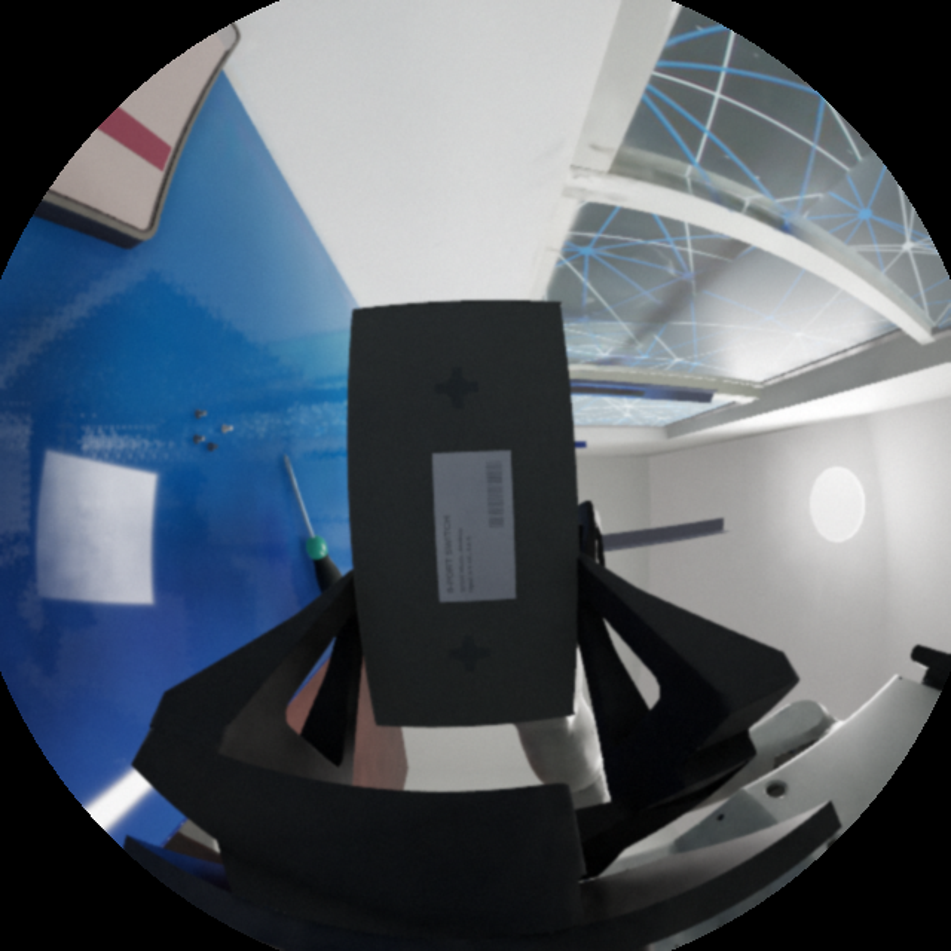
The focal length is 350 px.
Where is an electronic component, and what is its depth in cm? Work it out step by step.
Pixel: (449, 596)
Edges: (352, 518), (577, 509)
Apparent size = sqrt((577 - 352)**2 + (518 - 509)**2) = 225 px
Real size ~ 6.8 cm
Depth = focal length * real size / apparent size = 350 * 6.8 / 225 = 10.6 cm
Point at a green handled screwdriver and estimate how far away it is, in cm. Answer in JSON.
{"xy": [327, 574], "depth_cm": 27.2}
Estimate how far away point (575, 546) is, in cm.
10.3
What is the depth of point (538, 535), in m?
0.10
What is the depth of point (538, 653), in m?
0.10
